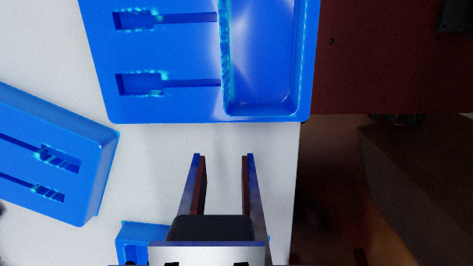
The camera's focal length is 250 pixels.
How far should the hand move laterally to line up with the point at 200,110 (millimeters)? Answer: Left 16 millimeters.
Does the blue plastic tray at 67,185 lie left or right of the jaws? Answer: Left.
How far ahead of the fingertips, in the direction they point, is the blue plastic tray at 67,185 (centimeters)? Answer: 2.9 centimeters.
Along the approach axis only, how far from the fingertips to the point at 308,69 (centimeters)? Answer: 3.9 centimeters.
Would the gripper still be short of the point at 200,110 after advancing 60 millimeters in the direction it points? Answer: Nope.
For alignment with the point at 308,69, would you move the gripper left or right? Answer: Right.
